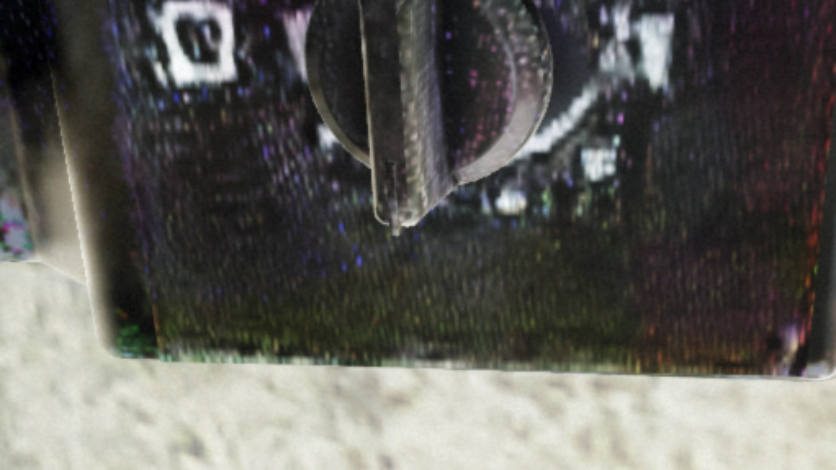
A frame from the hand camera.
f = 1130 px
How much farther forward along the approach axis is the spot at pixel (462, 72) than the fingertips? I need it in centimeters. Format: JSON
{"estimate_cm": 8.5}

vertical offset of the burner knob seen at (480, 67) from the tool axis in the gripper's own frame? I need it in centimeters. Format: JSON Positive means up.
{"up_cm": 0.7}

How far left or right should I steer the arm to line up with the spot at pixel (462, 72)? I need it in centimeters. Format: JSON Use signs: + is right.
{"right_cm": -0.8}

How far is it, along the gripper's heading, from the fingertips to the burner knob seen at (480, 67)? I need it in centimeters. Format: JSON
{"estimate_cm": 8.5}

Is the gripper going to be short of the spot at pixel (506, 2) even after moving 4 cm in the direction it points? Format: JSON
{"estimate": true}

